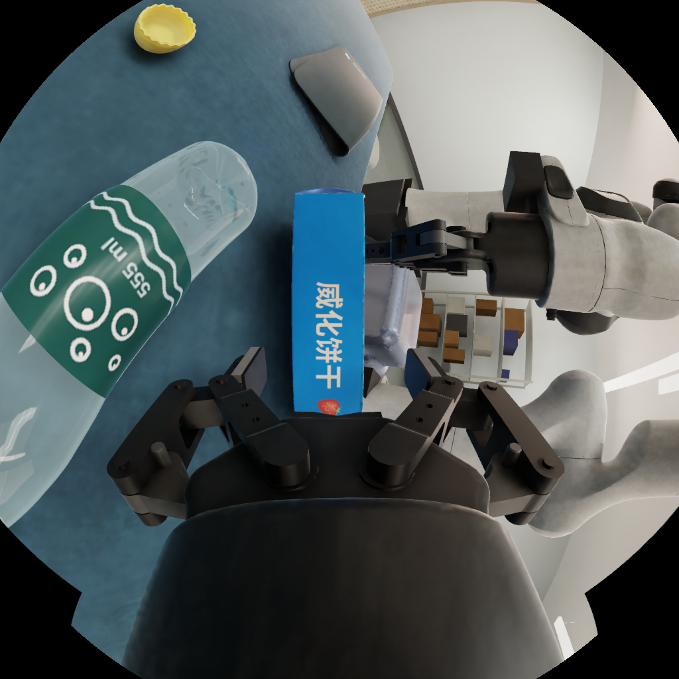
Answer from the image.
Question: Work out how far the blue cookie box at pixel [315, 262] is from the camera's viewpoint. Measure in mm. Answer in a sentence.
Answer: The blue cookie box at pixel [315, 262] lies at roughly 171 mm from the camera.

Question: Work out how far the clear water bottle at pixel [66, 309] is from the camera's viewpoint. Measure in mm. Answer in a sentence.
Answer: Relative to the camera, the clear water bottle at pixel [66, 309] sits at a depth of 50 mm.

Question: Is the spot at pixel [89, 514] more in the foreground than the spot at pixel [154, 549]? Write 1 for yes and 0 for no.
Answer: 1

Question: How much further from the camera does the spot at pixel [411, 233] appear to be than the spot at pixel [137, 520]? Measure in mm. Answer in a sentence.
Answer: The spot at pixel [411, 233] sits deeper in the scene than the spot at pixel [137, 520], by 77 mm.

Question: What is the depth value of the spot at pixel [225, 345]? Measure in mm. Answer in a sentence.
Answer: From the viewpoint of this photo, the spot at pixel [225, 345] is 184 mm away.

Question: Taking depth into account, what's the distance between the blue cookie box at pixel [315, 262] and the spot at pixel [225, 345]? Measure in mm. Answer in a sentence.
Answer: As the crow flies, the blue cookie box at pixel [315, 262] to the spot at pixel [225, 345] is 88 mm.

